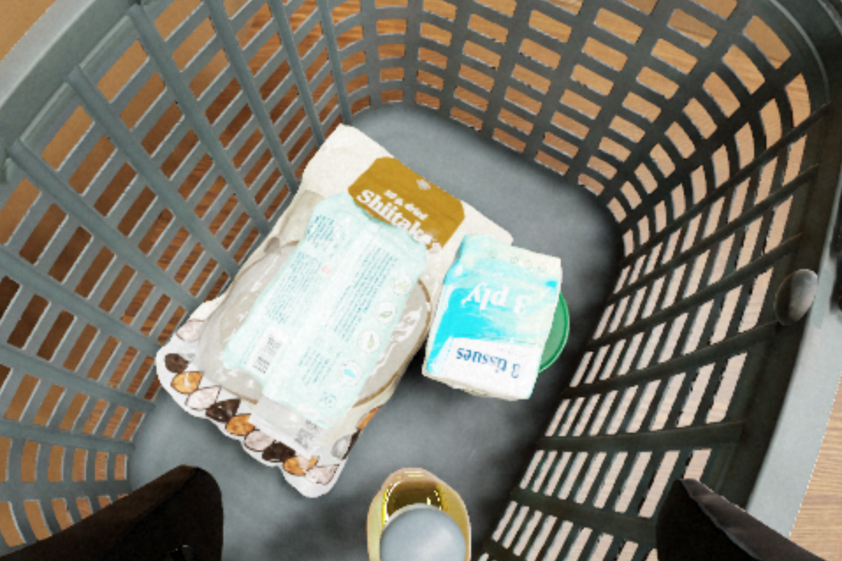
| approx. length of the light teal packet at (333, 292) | 4.9 inches |
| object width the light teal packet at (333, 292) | 3.1 inches |
